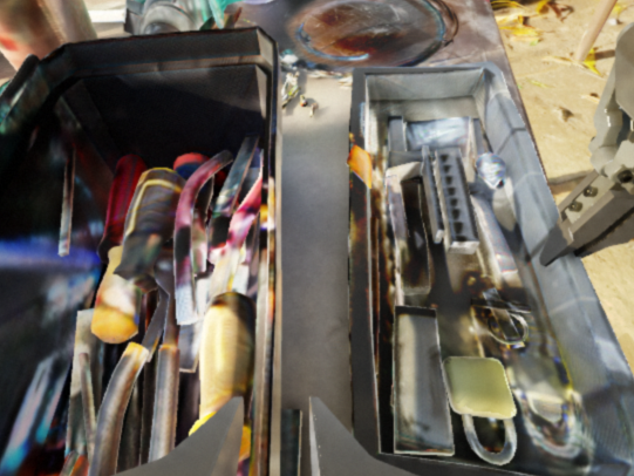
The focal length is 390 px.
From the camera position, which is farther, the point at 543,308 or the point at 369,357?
the point at 543,308

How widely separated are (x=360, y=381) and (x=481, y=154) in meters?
0.19

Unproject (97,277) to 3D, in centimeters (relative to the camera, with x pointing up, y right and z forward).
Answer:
(-2.6, -14.3, 24.6)

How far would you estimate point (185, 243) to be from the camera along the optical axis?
198mm

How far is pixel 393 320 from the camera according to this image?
0.23 metres

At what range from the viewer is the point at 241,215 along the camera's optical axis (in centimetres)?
20.2

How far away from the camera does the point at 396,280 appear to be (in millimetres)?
235

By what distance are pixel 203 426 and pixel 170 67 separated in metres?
0.23

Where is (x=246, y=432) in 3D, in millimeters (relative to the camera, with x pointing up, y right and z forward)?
(-63, -23, 123)

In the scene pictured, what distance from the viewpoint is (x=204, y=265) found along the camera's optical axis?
206mm

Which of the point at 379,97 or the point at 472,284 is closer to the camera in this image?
the point at 472,284

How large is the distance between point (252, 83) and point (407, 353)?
185mm

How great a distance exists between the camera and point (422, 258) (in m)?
0.24

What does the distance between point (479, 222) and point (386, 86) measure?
14.6 centimetres

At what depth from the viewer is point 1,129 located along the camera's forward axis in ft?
0.62

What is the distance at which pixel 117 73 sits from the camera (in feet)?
0.78

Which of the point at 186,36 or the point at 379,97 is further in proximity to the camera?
the point at 379,97

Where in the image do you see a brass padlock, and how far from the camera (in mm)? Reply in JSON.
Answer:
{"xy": [468, 379], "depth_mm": 192}

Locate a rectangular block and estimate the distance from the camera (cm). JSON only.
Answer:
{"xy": [415, 368], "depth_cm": 20.0}
